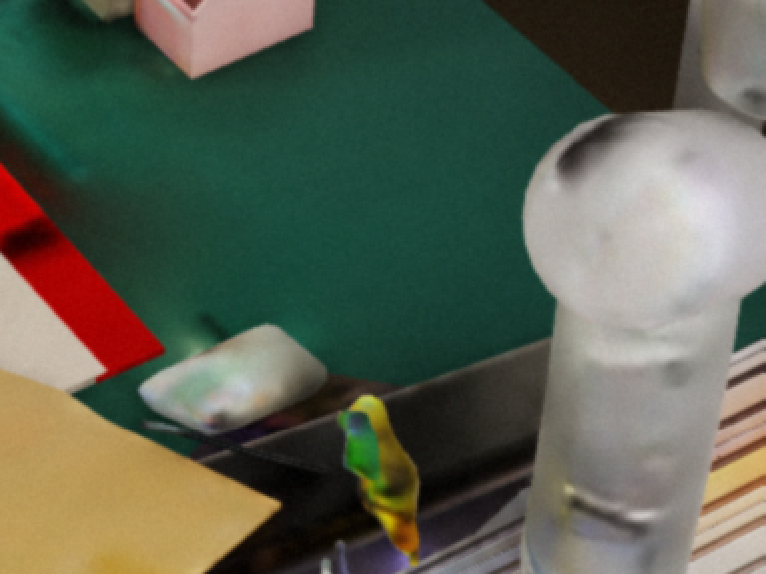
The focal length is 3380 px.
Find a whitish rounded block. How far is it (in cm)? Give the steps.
Pixel: (236, 377)
Opposite edges: (164, 416), (306, 350)
Apparent size = sqrt((306 - 164)**2 + (416 - 350)**2) = 157 px
Physical size ~ 11.5 cm
Depth = focal length * physical size / apparent size = 3380 * 11.5 / 157 = 247.6 cm
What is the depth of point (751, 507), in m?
2.421
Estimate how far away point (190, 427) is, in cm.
245.8
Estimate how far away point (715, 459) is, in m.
2.453
